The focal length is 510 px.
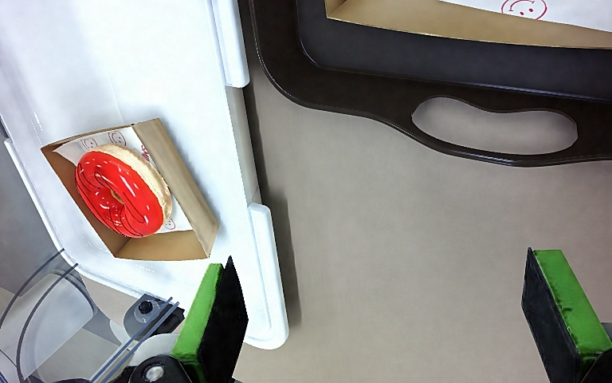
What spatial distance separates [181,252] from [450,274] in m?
0.24

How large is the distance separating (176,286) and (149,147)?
0.668 feet

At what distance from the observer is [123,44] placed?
38.6 cm

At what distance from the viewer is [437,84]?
283mm

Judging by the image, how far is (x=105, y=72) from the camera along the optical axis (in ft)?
1.36

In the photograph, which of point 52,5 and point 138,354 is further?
point 52,5

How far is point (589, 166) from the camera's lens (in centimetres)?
27.5

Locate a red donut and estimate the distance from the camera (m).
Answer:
(110, 190), 0.466 m

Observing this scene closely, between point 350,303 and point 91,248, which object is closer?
point 350,303

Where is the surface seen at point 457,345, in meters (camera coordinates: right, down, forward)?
(0.120, 0.122, 0.405)

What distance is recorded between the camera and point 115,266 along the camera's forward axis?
1.896 ft

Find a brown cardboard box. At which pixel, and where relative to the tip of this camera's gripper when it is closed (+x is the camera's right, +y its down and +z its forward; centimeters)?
(462,26), offset (4.9, -9.6, 7.0)

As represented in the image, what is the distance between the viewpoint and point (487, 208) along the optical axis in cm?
32.1

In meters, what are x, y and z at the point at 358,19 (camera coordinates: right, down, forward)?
(0.026, -0.085, 0.250)

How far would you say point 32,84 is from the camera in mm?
473

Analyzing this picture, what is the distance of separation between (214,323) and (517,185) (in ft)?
0.76

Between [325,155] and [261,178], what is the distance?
0.07 m

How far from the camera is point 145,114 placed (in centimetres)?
42.0

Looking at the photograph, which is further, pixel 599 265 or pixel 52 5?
pixel 52 5
